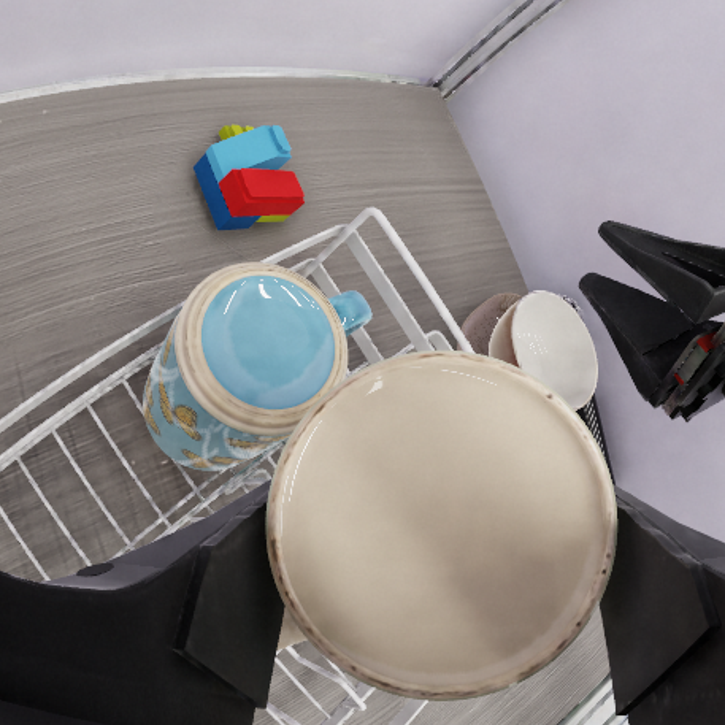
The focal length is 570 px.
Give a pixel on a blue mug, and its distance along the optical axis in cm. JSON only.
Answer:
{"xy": [259, 337], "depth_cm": 25.9}

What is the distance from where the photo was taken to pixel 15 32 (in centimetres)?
35.5

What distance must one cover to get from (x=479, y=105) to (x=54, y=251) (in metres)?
0.512

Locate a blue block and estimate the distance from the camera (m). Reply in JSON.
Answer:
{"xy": [237, 153], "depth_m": 0.421}

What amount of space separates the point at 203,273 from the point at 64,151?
160 millimetres

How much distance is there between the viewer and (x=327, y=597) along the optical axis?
0.358ft

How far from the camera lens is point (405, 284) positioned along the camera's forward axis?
519 millimetres

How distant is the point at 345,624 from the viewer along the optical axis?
0.351 feet

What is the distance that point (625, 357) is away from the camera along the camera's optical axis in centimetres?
29.6

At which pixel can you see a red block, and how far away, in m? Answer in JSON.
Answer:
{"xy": [264, 197], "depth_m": 0.419}

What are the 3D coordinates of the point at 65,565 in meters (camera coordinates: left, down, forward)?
(0.194, 0.119, 0.316)

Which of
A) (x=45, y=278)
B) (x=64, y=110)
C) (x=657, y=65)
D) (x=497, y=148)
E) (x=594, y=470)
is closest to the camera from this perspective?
(x=594, y=470)

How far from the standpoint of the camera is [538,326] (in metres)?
0.552

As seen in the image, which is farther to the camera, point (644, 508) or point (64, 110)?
point (64, 110)

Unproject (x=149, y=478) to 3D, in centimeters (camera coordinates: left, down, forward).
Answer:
(14.5, 7.2, 36.2)

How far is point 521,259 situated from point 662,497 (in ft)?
1.071

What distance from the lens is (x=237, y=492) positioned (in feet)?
1.272

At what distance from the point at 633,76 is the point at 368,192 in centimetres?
29.3

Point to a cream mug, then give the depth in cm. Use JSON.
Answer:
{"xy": [449, 583], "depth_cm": 10.7}

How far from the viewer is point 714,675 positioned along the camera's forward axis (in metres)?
0.065

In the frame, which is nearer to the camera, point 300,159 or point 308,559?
point 308,559
